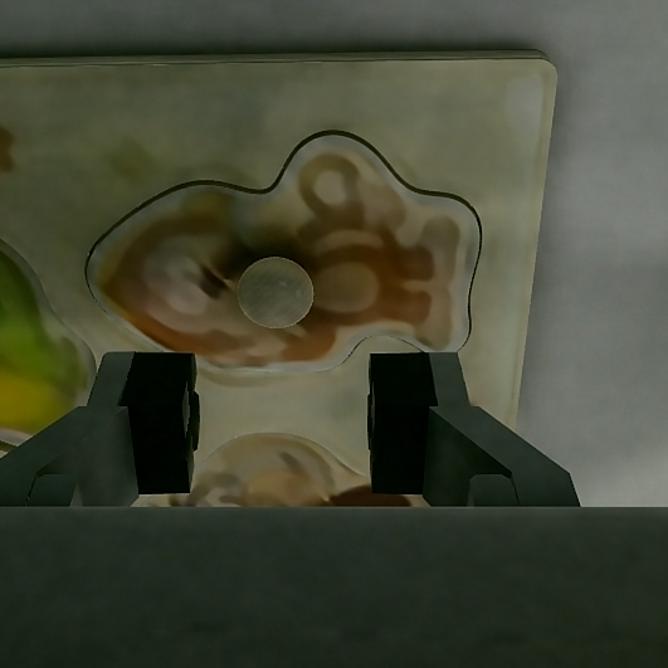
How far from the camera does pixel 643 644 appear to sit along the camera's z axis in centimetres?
9.8

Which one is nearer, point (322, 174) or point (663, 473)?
point (322, 174)

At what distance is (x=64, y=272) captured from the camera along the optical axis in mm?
175

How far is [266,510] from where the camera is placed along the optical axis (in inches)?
4.51

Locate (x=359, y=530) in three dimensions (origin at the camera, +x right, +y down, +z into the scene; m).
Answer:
(0.003, 0.022, 0.111)

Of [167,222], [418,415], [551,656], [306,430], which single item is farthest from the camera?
[306,430]

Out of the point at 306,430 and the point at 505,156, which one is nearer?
the point at 505,156

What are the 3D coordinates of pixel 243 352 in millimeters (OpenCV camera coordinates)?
(-17, 4, 185)

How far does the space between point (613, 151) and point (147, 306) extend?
0.09 meters

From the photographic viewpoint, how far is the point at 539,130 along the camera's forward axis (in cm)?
16.0

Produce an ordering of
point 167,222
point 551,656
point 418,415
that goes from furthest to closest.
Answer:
point 167,222
point 418,415
point 551,656

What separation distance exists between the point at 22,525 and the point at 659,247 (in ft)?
0.41

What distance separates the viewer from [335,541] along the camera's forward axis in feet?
0.36

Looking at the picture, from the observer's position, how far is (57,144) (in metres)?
0.16

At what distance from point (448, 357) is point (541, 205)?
0.03 metres

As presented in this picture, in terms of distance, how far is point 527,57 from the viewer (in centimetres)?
15.5

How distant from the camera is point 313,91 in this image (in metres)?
0.16

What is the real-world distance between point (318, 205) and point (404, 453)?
0.05m

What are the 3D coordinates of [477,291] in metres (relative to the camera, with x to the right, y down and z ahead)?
(0.026, -0.008, 0.178)

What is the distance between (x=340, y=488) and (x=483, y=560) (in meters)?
0.10

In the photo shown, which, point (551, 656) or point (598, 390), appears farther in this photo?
point (598, 390)

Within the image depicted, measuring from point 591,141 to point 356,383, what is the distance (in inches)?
2.47

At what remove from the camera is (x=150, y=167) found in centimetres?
16.4
